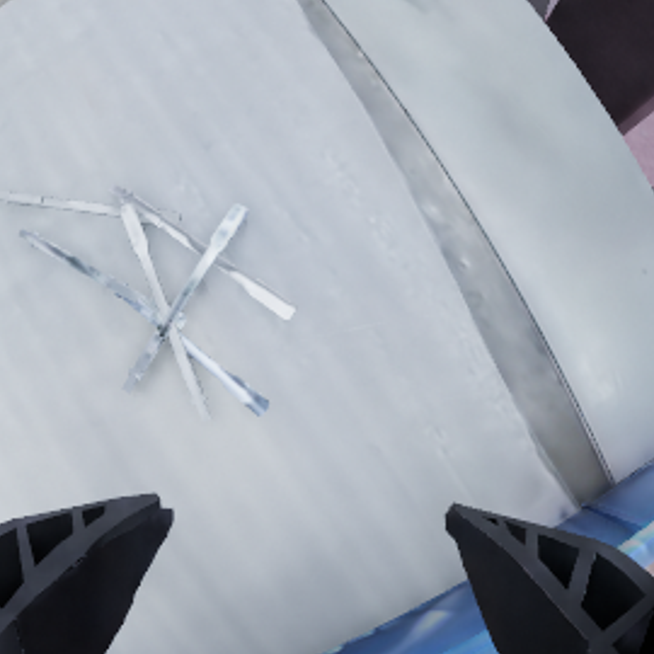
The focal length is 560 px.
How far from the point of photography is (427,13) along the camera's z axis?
0.248 metres

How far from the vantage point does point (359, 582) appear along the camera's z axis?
230 millimetres

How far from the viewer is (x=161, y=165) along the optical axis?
244 mm

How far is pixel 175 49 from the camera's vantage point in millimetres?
249

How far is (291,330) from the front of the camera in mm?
238

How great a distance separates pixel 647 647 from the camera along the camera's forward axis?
65mm

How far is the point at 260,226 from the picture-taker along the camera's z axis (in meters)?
0.242

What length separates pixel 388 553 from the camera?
0.231 m

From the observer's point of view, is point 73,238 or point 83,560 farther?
point 73,238

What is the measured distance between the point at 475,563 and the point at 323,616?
0.158 meters

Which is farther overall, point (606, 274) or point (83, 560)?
point (606, 274)

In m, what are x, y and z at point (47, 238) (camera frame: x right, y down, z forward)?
(-0.134, -0.045, 0.243)

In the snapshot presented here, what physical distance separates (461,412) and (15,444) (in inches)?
8.27

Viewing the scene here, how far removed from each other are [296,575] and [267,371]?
9.2 cm

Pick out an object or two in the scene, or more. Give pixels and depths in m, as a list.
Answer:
- light gray sheet (13, 357): 0.239 m

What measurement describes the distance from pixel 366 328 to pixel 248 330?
51 mm

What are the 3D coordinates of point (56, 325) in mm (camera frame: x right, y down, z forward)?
(-126, -2, 240)
